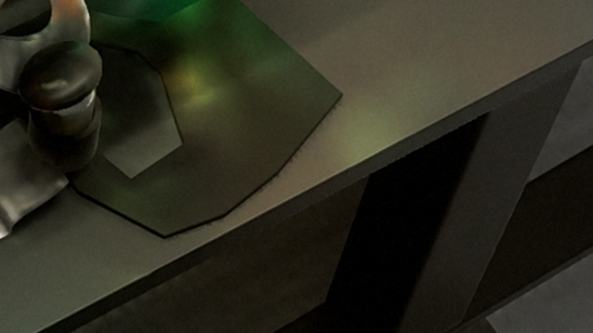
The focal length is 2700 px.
**distance from the cream ring at pixel (71, 68) to pixel (527, 25) (m)? Number only.**
0.26

**distance from pixel (58, 314) to pixel (496, 237) (m)? Number only.**
0.74

**distance from pixel (472, 304) to pixel (213, 88) (m)? Number only.**
0.83

**distance from pixel (197, 289) to pixel (126, 309) (m)? Number only.**
0.06

**For this photo, is the cream ring at pixel (71, 68) or pixel (496, 237) closer to the camera?**
cream ring at pixel (71, 68)

**Estimate the distance from the camera to pixel (213, 88). Measure in m. Number only.**
1.24

